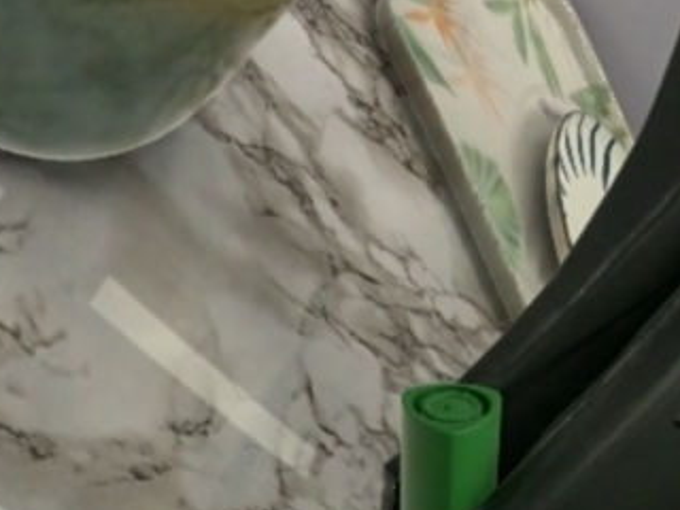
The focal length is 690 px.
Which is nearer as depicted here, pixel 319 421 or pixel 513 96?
pixel 319 421

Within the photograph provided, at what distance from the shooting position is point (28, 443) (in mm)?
160

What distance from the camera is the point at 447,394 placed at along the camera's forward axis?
0.265 ft

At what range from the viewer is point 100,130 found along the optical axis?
159 mm

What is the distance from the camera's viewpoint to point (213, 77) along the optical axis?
0.164 metres

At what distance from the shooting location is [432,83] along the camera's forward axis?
1.159 ft

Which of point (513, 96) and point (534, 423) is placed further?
point (513, 96)

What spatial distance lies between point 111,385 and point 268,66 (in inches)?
5.74

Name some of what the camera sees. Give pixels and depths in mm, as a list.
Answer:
- green pen cap (432, 468): 74 mm

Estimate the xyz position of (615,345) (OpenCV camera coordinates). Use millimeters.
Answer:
(41, 13, 98)

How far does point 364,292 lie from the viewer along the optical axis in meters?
0.272

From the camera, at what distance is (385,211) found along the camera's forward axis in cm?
29.8

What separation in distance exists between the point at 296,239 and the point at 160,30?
0.417 ft

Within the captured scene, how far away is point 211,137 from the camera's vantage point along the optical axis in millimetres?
239

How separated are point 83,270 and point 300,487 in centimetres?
9.8

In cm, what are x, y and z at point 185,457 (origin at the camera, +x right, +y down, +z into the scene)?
(-4.5, 5.8, 19.2)

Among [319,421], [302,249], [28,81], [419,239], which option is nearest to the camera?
[28,81]
